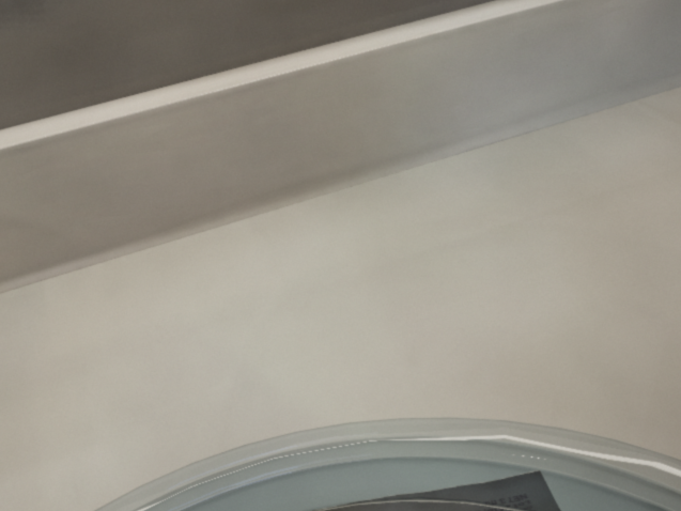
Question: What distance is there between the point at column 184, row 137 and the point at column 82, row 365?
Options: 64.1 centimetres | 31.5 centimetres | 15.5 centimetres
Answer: 15.5 centimetres

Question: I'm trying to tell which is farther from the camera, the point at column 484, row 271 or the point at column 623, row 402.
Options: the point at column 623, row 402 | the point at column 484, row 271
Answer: the point at column 484, row 271

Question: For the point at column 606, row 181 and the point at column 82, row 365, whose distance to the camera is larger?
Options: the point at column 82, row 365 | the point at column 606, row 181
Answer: the point at column 606, row 181

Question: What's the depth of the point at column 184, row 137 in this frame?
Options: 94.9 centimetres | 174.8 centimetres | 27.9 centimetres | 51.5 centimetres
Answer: 51.5 centimetres

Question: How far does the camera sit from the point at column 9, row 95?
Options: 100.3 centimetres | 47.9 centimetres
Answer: 47.9 centimetres

